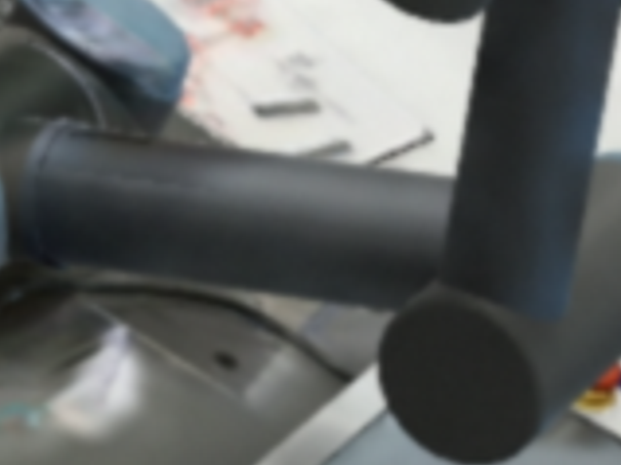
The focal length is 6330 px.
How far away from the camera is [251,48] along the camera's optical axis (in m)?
4.612

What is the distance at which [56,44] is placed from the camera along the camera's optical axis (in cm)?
389.3

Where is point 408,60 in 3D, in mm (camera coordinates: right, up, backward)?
(72, 127, -4699)

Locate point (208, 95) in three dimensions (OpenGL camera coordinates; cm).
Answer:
(-7.3, 9.8, -454.3)

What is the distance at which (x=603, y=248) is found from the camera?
3587 mm

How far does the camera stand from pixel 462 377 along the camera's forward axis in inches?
138.35

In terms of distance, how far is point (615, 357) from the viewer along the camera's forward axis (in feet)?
11.777

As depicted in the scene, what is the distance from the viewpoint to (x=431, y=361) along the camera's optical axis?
3520 millimetres

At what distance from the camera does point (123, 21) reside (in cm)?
392.7

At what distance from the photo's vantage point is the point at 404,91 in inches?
183.64

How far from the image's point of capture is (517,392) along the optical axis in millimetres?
3501

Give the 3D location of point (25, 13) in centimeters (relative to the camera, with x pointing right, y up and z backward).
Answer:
(-17.6, 13.5, -391.2)
